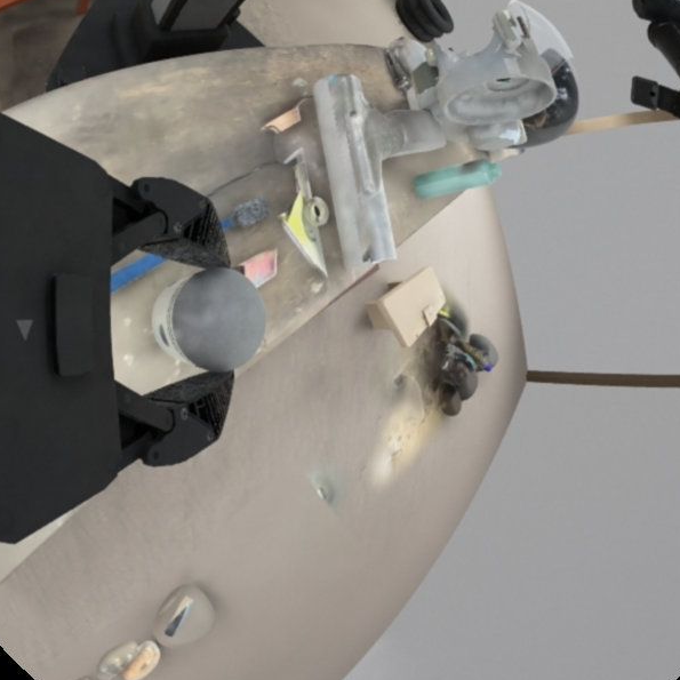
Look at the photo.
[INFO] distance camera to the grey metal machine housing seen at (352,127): 263 millimeters
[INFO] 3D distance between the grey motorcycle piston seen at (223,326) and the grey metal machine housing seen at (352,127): 221 millimeters
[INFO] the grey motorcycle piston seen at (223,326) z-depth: 171 millimeters
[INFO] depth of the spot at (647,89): 226 millimeters
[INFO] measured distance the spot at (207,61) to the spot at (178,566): 1200 millimeters
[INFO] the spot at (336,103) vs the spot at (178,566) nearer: the spot at (336,103)
